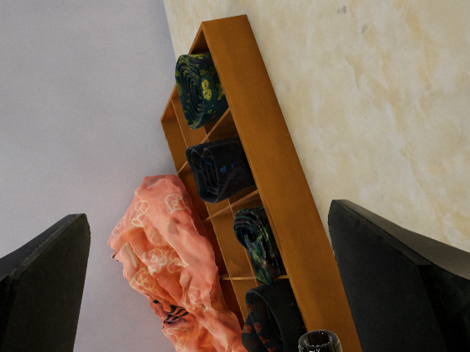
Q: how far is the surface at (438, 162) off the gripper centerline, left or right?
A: 15.1 centimetres right.
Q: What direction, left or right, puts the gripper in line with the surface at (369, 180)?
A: Right.
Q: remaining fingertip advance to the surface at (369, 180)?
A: Approx. 11.1 centimetres.
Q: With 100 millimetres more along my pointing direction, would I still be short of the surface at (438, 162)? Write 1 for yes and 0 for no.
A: 0
